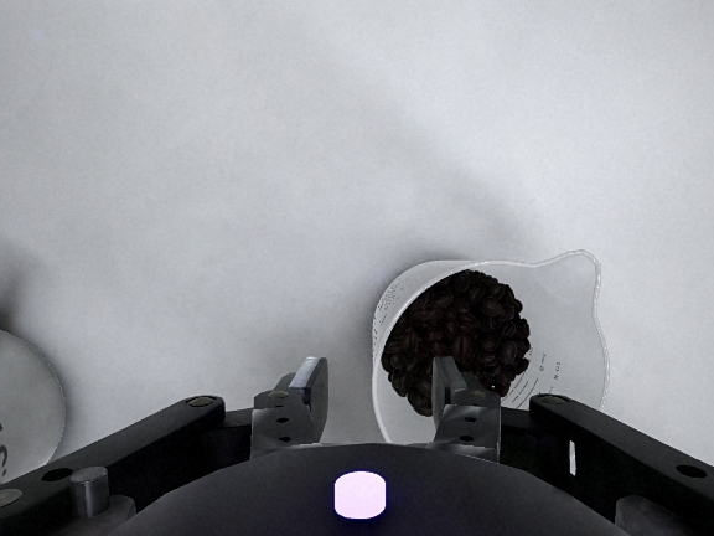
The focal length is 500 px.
Determine the distance from pixel <392, 134> to the beans at <505, 292>. [cm] Just the number. Answer: 9.3
Q: distance between pixel <62, 175> and pixel <216, 201>, in cm? Just the number. Answer: 6.8
distance from pixel <124, 505> to pixel <34, 434>, in cm? Just the number. Answer: 16.0
What distance is pixel <201, 235> from the camera at, in cm? Just the number. Answer: 24.1
The beans at <505, 292>: how much farther than pixel <124, 505>, in cm? Just the number. Answer: 12.0
